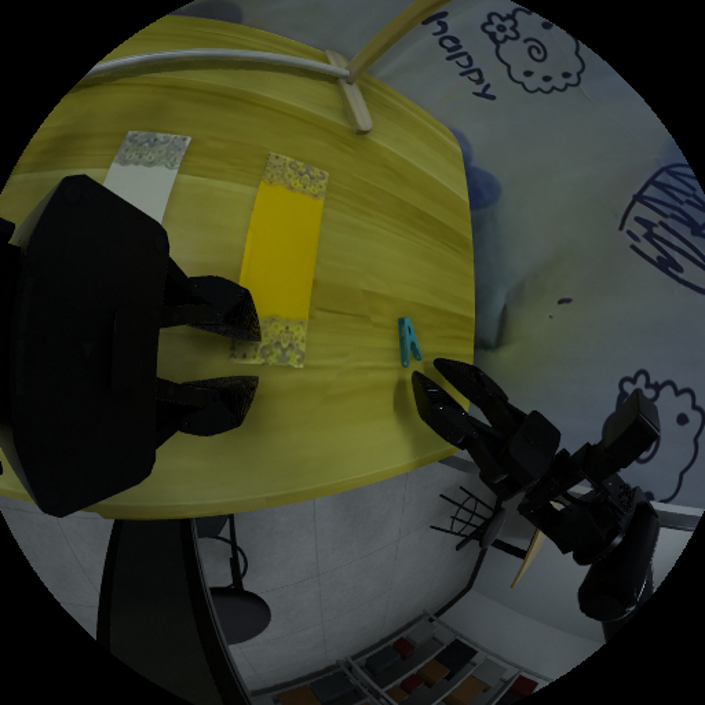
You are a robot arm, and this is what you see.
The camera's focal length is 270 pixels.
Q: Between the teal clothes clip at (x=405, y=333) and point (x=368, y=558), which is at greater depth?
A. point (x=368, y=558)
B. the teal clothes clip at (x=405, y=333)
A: A
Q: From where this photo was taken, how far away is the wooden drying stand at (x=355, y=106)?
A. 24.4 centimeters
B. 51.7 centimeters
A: A
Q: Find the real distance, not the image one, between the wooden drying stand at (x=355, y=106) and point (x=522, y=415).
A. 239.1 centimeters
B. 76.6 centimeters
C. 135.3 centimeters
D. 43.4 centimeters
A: D
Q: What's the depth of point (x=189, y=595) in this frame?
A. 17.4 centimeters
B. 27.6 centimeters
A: A
